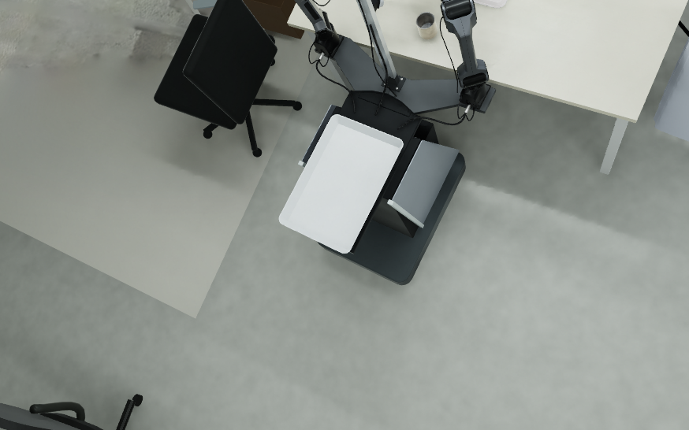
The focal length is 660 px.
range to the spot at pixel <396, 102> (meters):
2.4
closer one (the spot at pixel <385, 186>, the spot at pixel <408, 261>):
spot at pixel <385, 186>
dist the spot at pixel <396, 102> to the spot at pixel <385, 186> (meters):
0.3
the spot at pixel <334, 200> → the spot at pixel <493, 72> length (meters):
0.7
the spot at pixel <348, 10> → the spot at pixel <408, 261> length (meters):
1.1
